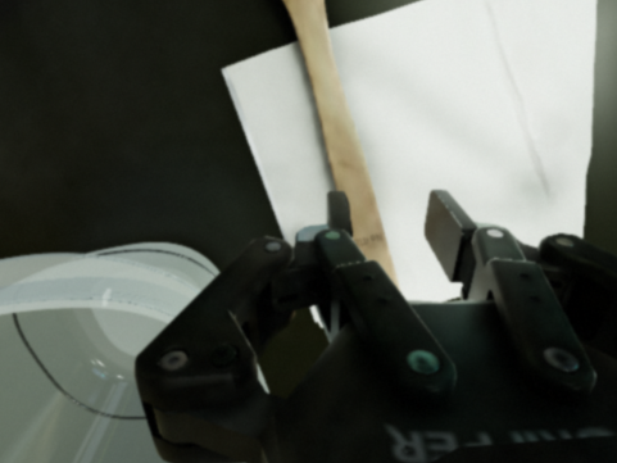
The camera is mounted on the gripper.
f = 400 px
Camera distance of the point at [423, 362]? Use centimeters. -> 7.2 cm
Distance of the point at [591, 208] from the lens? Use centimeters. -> 22.6 cm
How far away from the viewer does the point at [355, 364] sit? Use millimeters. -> 82 mm
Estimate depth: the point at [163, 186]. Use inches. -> 8.4 in
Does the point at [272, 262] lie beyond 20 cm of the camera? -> nope
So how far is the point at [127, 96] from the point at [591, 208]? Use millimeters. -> 255 mm
